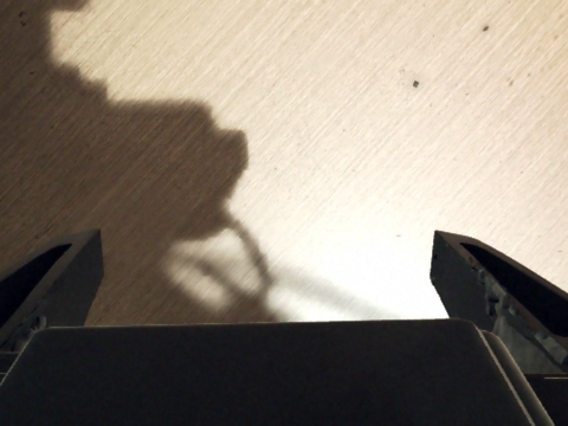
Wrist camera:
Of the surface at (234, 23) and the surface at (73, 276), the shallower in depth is the surface at (73, 276).
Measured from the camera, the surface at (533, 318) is 0.092 metres away.
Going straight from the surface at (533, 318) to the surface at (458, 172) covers 0.210 metres.
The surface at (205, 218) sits 0.285 metres from the camera.
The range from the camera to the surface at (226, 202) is 0.286 metres.
